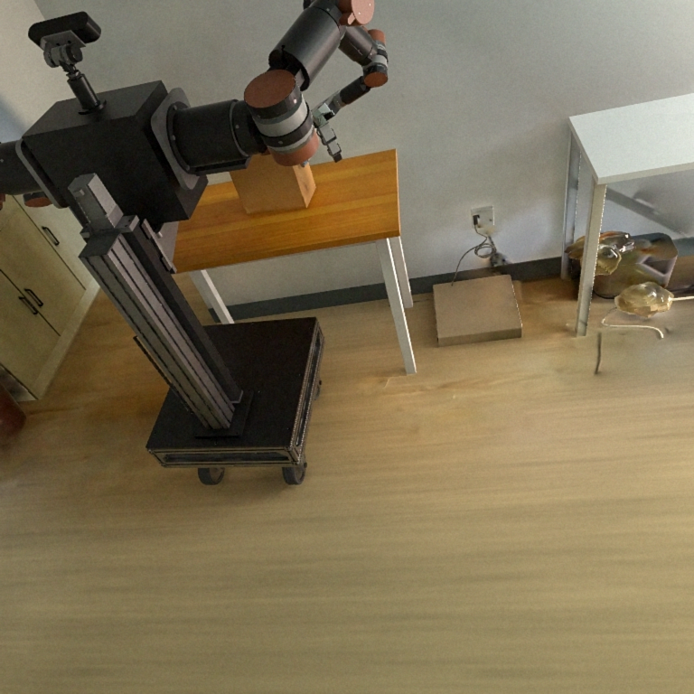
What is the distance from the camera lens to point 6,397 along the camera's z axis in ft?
8.046

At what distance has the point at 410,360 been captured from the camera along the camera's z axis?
217.1cm

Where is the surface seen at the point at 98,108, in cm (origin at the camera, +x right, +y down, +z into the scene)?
(-57.9, -55.6, 126.8)

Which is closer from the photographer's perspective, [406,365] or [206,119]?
[206,119]

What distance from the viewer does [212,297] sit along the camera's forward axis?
250.5 centimetres

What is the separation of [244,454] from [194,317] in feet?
1.745

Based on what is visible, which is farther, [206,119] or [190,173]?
[190,173]

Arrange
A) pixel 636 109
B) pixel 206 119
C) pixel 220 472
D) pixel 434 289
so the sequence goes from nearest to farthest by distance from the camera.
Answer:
pixel 206 119, pixel 636 109, pixel 220 472, pixel 434 289

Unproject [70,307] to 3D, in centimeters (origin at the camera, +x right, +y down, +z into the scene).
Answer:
(-149.7, -21.3, 294.3)

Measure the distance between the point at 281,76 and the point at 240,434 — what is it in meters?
1.061

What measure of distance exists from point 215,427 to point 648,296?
1.676m

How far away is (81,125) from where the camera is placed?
48.29 inches

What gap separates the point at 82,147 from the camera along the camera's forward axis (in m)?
1.270

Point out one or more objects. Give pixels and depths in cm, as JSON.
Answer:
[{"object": "flat box", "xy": [474, 323], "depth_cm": 226.2}]

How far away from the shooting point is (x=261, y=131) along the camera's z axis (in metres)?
1.234

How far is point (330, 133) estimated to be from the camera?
1609 millimetres

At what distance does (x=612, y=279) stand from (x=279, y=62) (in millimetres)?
1609

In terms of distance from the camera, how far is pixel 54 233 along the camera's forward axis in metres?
2.884
